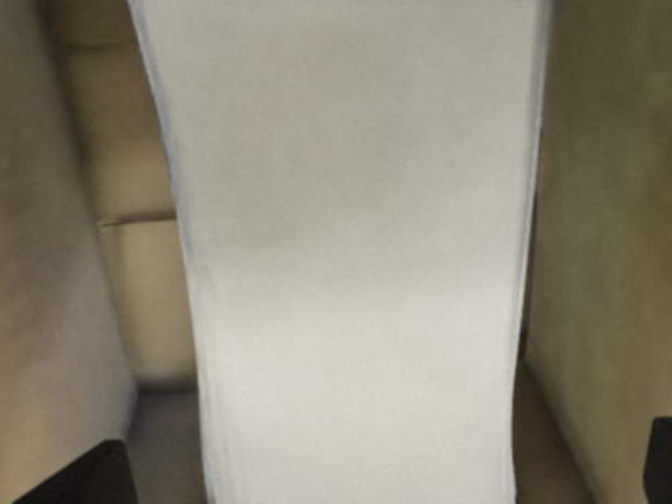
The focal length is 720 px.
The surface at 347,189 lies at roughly 163 millimeters from the camera.
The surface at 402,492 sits 200 millimeters from the camera.
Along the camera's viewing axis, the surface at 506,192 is 164 millimeters out.
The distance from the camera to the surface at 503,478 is 197 millimeters.
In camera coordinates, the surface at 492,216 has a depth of 167 millimeters.
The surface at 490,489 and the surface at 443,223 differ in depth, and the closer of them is the surface at 443,223.
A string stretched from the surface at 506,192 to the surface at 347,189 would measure 37 millimeters.
